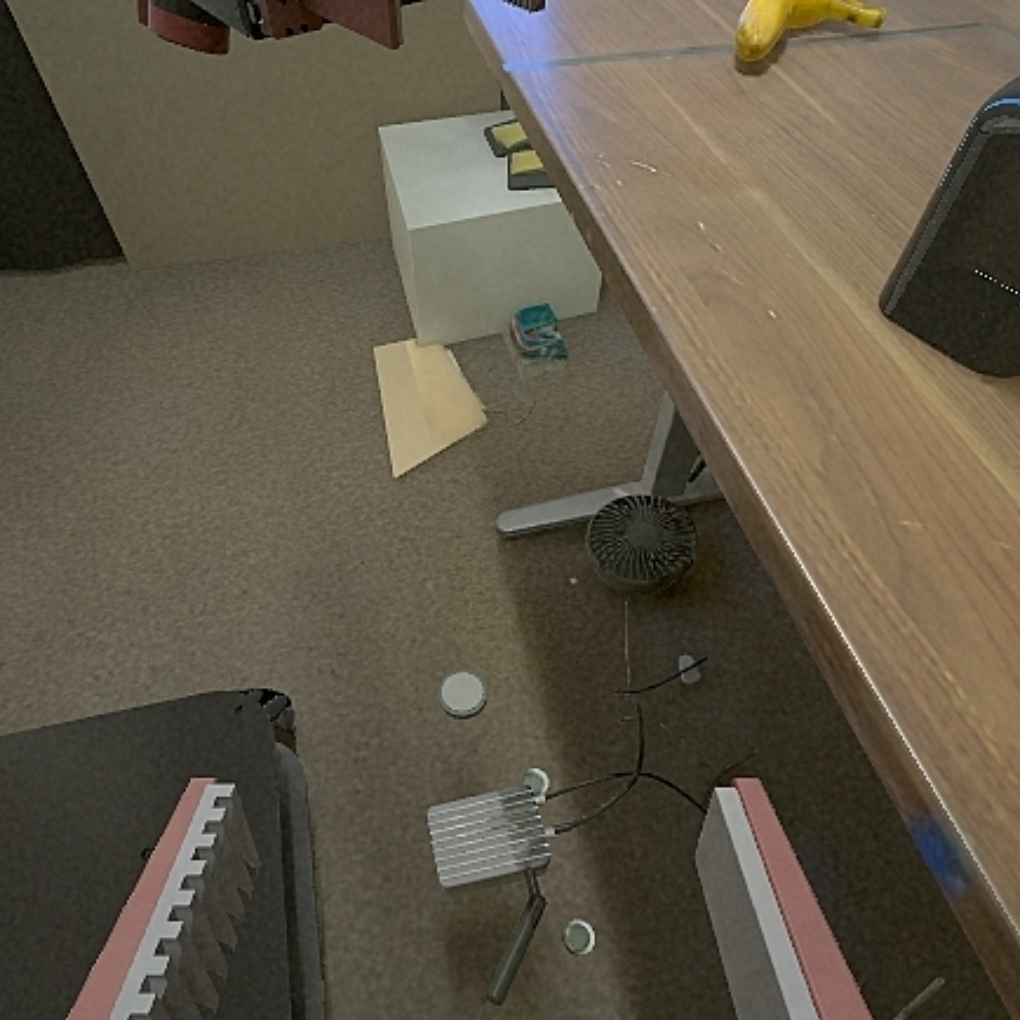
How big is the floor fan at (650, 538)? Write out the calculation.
Real span: about 21.3 cm
Endpoints: (594, 566), (690, 519)
Span in the image = sqrt((690 - 594)^2 + (566 - 519)^2) = 107 px
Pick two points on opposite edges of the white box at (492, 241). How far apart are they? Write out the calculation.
Real span: about 56.0 cm
Endpoints: (465, 115), (510, 319)
Span in the image = sqrt((510 - 465)^2 + (319 - 115)^2) = 209 px
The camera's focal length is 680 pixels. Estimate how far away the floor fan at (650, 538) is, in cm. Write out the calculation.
Depth = focal length * real span / span in the image = 680 * 21.3 / 107 = 135.4 cm
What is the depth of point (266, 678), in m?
1.200
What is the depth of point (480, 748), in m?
1.126
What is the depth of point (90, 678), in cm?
120.1
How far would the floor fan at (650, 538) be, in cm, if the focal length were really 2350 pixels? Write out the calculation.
Depth = focal length * real span / span in the image = 2350 * 21.3 / 107 = 467.8 cm
